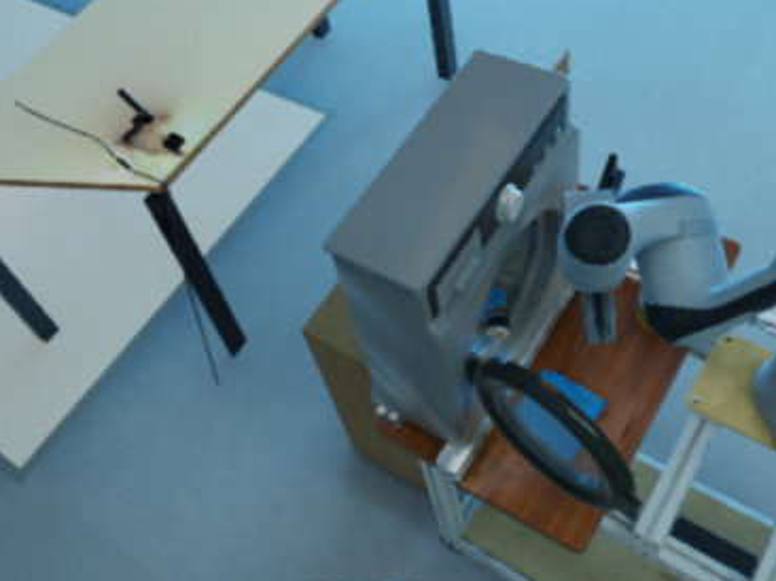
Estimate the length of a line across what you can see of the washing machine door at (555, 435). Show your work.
Real size ≈ 27.9 cm
Edges: (476, 356), (639, 519)
Size in the image = sqrt((639 - 476)^2 + (519 - 356)^2) = 231 px
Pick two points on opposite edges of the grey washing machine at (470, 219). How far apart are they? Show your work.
Real size ≈ 51.6 cm
Edges: (373, 380), (561, 72)
Size in the image = sqrt((561 - 373)^2 + (380 - 72)^2) = 361 px
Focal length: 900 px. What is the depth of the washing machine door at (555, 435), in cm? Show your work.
Depth = focal length * real size / size in the image = 900 * 27.9 / 231 = 108.7 cm
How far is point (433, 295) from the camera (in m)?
1.069
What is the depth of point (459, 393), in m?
1.235
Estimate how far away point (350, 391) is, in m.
1.879
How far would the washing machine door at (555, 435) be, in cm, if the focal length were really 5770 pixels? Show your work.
Depth = focal length * real size / size in the image = 5770 * 27.9 / 231 = 696.9 cm
